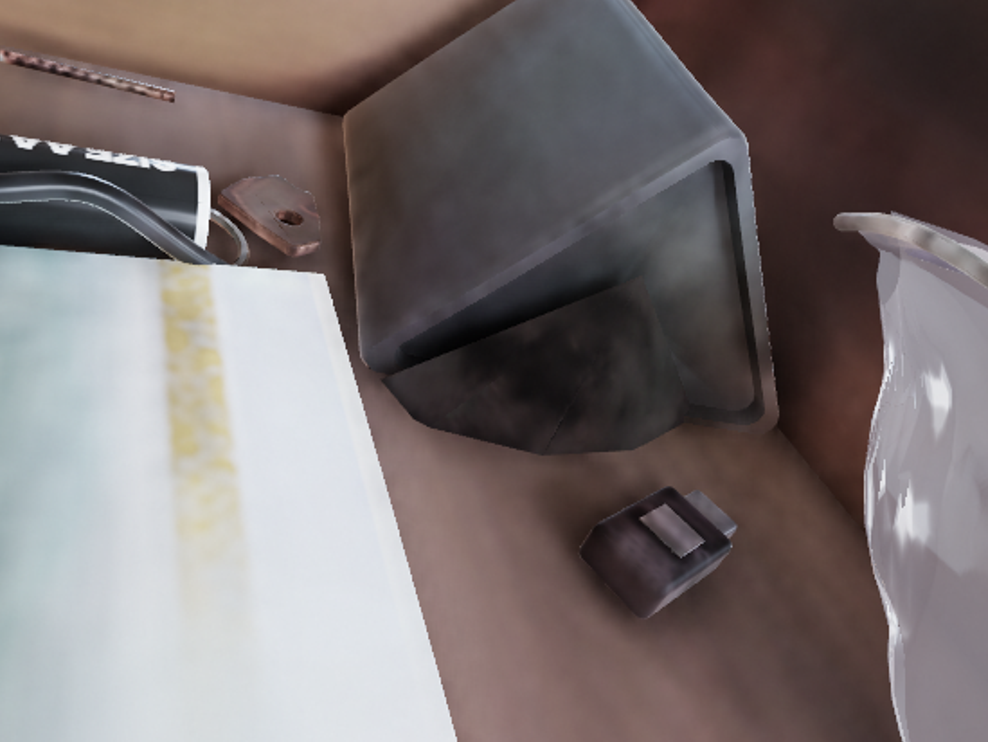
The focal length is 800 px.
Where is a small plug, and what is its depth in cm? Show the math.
Pixel: (625, 550)
Opposite edges: (631, 505), (691, 585)
Size in the image = sqrt((691 - 631)**2 + (585 - 505)**2) = 100 px
True size ~ 1.1 cm
Distance from the camera = focal length * true size / size in the image = 800 * 1.1 / 100 = 8.8 cm
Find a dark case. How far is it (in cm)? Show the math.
Pixel: (547, 269)
Opposite edges: (351, 234), (752, 188)
Size in the image = sqrt((752 - 351)**2 + (234 - 188)**2) = 404 px
True size ~ 6.1 cm
Distance from the camera = focal length * true size / size in the image = 800 * 6.1 / 404 = 12.1 cm
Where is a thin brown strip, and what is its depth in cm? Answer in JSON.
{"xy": [76, 74], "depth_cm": 14.8}
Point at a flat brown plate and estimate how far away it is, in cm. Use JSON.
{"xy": [278, 199], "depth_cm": 13.2}
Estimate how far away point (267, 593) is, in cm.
7.3
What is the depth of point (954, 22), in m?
0.12
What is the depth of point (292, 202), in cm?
13.3
